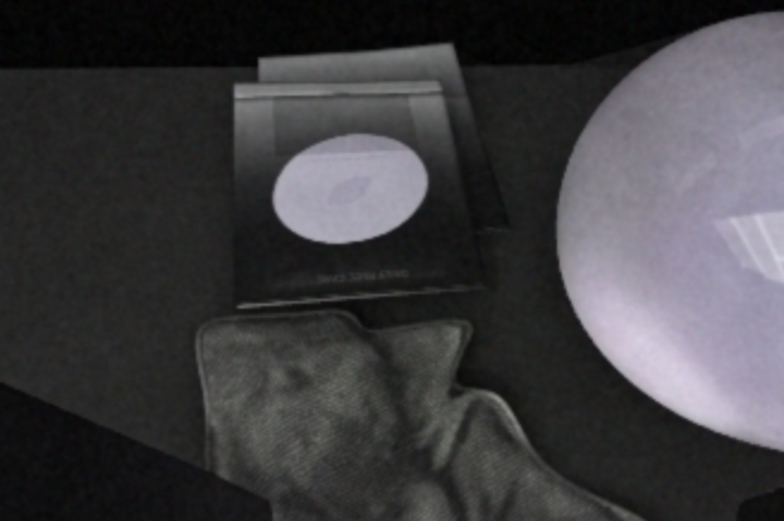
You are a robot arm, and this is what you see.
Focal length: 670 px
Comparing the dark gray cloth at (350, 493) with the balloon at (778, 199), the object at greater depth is the dark gray cloth.
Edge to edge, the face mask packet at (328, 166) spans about 12.5 cm.
